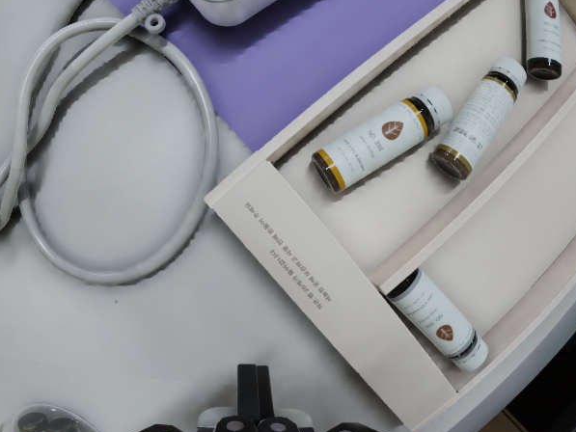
What's the depth to the spot at pixel column 143, row 183? [cm] Leave out the unit. 21.3
how far away is the spot at pixel column 483, row 364 from the camera in this shot
[cm] Leave out the unit. 20.7
is the camera less than 40 cm away from the spot at pixel column 123, row 156
Reply YES or NO. YES.
What's the length of the vector from the spot at pixel column 143, row 183 to the spot at pixel column 138, row 400? [cm] Leave out the unit. 14.1
Depth reading at the spot at pixel column 138, row 400? [cm] Leave out the unit. 22.4
How far away does the spot at pixel column 318, row 44 sit from the point where this was shot? [cm] Leave out the unit. 21.0
If I'm looking through this camera, how far away is the spot at pixel column 167, row 198? [cm] Leave out the unit. 21.5
Roughly how far is the spot at pixel column 167, row 198 from the spot at pixel column 318, row 44 in the actual scene? [cm] Leave out the unit. 12.3
